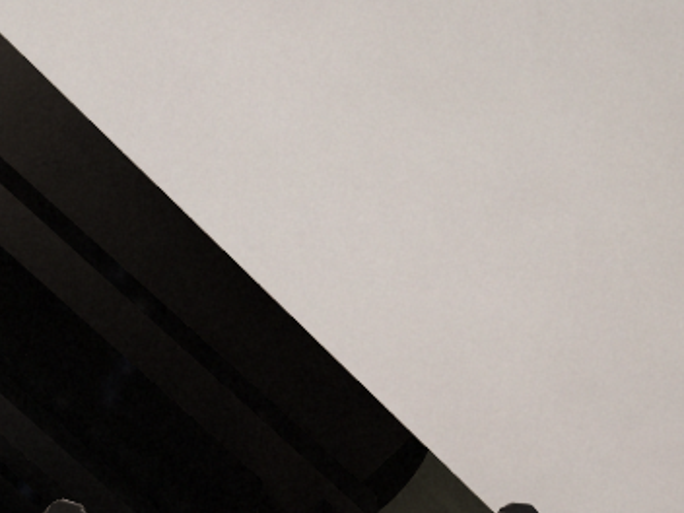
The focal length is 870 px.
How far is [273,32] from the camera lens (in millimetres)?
203

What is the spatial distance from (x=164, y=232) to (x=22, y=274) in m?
0.13

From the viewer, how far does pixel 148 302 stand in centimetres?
75.7

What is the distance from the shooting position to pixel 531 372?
0.22 meters

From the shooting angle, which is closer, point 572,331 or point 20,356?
point 572,331

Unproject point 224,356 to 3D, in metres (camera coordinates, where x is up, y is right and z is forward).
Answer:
(-0.092, -0.108, 0.793)

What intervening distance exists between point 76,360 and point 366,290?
497 millimetres

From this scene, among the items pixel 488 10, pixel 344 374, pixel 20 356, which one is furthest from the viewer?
pixel 344 374

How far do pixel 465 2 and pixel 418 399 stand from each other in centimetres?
9.5

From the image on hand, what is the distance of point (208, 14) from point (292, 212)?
51 millimetres

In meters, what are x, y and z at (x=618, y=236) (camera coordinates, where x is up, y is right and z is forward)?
(0.005, 0.065, 0.212)

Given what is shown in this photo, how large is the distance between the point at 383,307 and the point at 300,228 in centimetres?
2.8

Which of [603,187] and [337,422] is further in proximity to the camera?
[337,422]

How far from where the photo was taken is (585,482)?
0.22 meters

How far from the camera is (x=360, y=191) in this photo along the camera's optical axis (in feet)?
0.69

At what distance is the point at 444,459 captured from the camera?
0.728ft

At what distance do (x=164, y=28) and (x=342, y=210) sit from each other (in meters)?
0.06

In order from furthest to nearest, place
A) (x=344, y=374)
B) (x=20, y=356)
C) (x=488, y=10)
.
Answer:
(x=344, y=374) → (x=20, y=356) → (x=488, y=10)

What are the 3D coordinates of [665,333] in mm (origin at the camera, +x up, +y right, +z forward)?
(-18, 77, 216)

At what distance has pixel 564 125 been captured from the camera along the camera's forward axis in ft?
0.68

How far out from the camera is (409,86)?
0.21m

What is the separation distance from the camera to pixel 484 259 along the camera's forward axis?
21.3cm

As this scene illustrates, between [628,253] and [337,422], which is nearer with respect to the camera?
[628,253]
